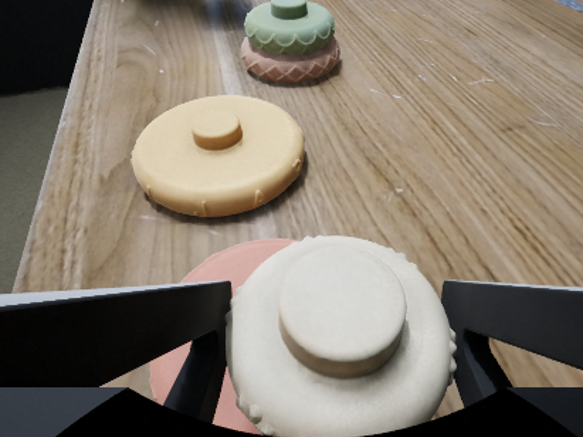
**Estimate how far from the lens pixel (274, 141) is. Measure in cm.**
about 20.4 cm

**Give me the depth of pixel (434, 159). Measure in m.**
about 0.216 m

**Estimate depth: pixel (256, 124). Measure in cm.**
about 21.4 cm

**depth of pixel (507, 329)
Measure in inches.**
about 2.4 in

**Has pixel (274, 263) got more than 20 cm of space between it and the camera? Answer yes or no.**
no

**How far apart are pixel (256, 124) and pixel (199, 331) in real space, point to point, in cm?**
about 16.2 cm

